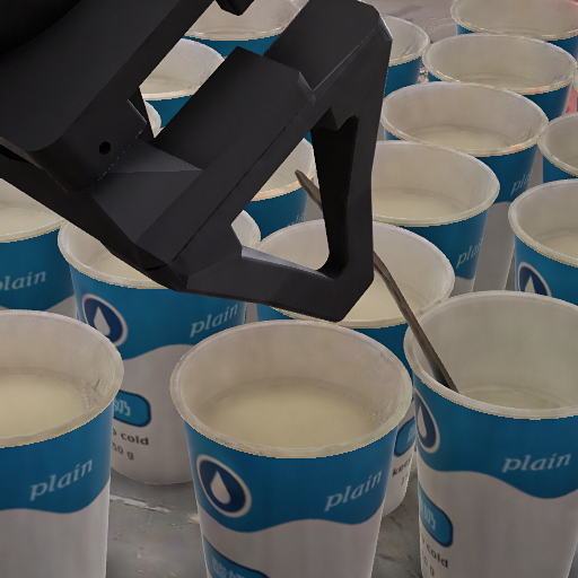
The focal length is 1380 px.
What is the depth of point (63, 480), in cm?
39.8
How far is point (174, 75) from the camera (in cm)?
66.1
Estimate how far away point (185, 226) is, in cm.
25.0
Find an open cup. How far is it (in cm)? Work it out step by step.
Position in the image: (260, 432)
Edge pixels: (187, 448), (393, 448)
Size in pixels = 393 − 187 = 206 px
Physical size ≈ 6.0 cm
Depth = focal length × physical size / size in pixels = 1380 × 6.0 / 206 = 40.2 cm
